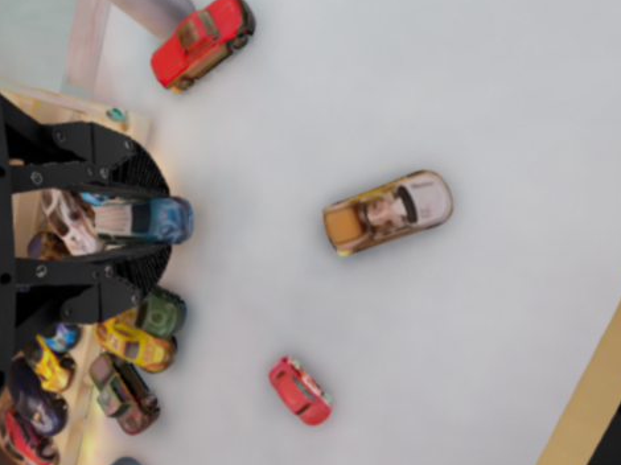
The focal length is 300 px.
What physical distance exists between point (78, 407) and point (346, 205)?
10.66 inches

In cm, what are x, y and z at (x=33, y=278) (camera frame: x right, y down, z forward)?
(-8.4, 1.4, 8.2)

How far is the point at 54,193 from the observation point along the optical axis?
19.4cm

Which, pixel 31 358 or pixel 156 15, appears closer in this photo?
pixel 156 15

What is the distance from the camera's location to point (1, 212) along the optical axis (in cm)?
6.0

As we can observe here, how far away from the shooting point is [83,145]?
10.4 cm

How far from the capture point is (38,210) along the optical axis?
8.80 inches

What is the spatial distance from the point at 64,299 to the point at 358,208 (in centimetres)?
13.2

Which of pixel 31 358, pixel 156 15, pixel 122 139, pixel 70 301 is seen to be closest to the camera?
pixel 70 301

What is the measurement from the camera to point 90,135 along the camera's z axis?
0.108 m

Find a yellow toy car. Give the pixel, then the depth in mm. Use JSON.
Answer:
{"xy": [44, 358], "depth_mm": 211}

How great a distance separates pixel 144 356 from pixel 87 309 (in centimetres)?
11.7

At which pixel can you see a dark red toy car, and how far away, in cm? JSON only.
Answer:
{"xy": [126, 391], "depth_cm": 20.9}

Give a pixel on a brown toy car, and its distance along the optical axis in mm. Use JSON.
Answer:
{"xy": [360, 217], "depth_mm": 159}

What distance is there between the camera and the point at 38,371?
213 mm

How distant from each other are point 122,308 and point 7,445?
23.2 cm

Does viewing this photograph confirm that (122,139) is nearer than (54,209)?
Yes

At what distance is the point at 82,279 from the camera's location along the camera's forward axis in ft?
0.336

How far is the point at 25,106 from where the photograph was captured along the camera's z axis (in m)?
0.176

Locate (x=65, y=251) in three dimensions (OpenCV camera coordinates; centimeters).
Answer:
(-18.7, 1.5, 20.8)
